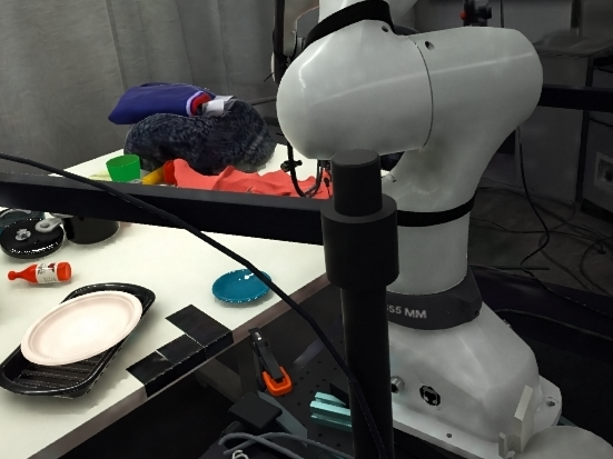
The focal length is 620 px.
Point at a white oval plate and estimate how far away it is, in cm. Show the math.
Pixel: (53, 339)
Edge pixels: (22, 353), (139, 302)
Span in pixels = √((139 − 22)² + (353 − 302)²) = 128 px
Real span ≈ 17.4 cm
Depth = focal length × real span ÷ span in pixels = 620 × 17.4 ÷ 128 = 84.3 cm
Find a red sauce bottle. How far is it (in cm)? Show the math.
Pixel: (33, 271)
Edge pixels: (7, 276), (71, 271)
Span in pixels = √((71 − 7)² + (276 − 271)²) = 64 px
Real span ≈ 11.2 cm
Depth = focal length × real span ÷ span in pixels = 620 × 11.2 ÷ 64 = 108.5 cm
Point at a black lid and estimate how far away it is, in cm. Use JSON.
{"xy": [36, 232], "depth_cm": 123.1}
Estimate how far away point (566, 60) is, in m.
2.589
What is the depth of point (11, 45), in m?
1.734
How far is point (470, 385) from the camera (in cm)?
59.8
